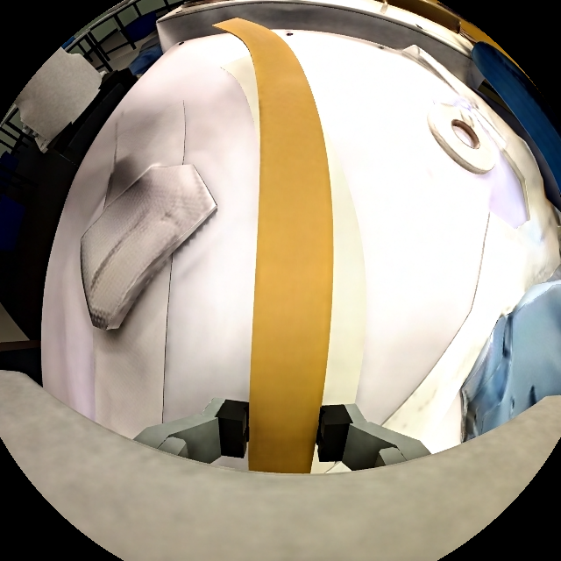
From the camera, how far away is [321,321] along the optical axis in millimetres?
74

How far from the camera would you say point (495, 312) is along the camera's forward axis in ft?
0.42

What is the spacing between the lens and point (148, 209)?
0.15 metres

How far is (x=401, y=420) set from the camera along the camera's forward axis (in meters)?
0.12

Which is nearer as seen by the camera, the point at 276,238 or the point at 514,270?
the point at 276,238

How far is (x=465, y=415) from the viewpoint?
0.12 metres

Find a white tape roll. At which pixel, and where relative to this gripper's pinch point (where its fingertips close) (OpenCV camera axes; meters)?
(448,138), offset (0.161, -0.193, 0.060)

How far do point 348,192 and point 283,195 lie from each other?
0.09 metres

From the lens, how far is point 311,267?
0.07 meters

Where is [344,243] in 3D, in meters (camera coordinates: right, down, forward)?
(0.043, -0.025, 0.143)

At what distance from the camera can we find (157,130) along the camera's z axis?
16.4 centimetres

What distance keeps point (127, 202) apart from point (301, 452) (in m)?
0.22

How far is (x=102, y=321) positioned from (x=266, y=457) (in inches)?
5.79

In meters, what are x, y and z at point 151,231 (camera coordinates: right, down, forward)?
(-0.094, -0.036, 0.140)

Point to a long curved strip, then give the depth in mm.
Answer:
(285, 252), 76 mm

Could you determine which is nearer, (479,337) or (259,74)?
(259,74)

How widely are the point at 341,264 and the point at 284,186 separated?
0.08 metres

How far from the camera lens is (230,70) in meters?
0.17
